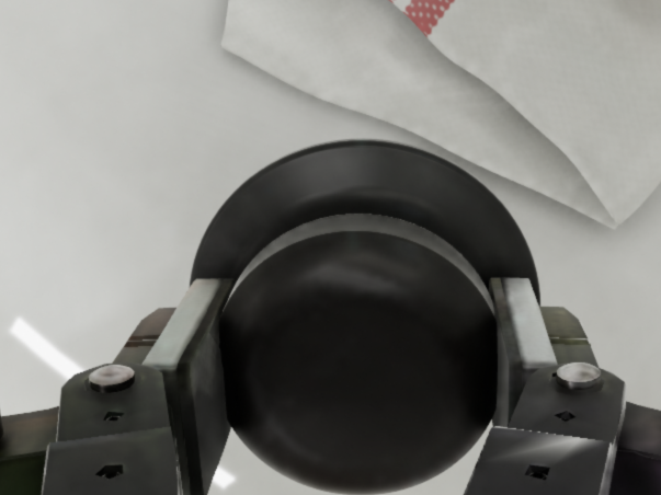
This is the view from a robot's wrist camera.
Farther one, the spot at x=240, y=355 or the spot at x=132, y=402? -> spot at x=240, y=355
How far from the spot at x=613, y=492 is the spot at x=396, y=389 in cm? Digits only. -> 3.9
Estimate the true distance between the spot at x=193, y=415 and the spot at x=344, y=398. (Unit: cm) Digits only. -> 2.3
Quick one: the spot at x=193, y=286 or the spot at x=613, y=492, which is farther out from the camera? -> spot at x=193, y=286
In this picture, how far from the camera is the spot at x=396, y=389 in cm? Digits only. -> 14.5
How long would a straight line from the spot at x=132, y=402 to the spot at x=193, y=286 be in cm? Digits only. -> 4.3
